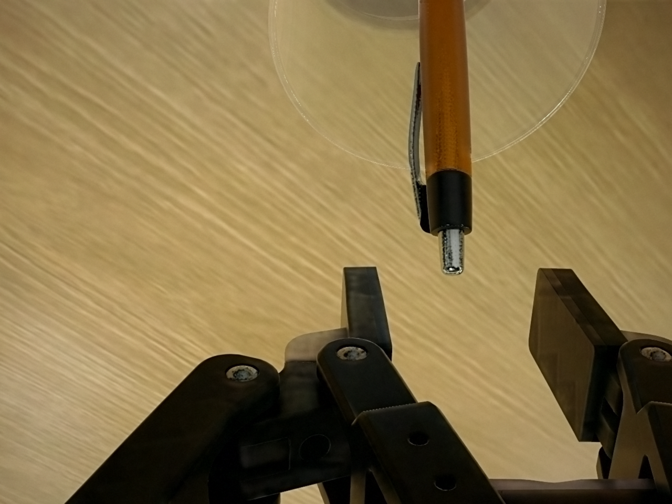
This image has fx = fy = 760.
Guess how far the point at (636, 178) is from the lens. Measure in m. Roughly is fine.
0.32 metres
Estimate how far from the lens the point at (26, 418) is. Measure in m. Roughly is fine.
0.42 metres
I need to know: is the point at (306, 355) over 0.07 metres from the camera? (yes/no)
yes
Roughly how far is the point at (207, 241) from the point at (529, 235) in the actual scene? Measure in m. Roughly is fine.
0.15 metres
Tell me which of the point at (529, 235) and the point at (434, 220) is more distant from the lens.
the point at (529, 235)
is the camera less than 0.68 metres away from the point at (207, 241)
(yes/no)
yes
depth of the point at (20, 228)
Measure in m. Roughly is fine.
0.33 metres
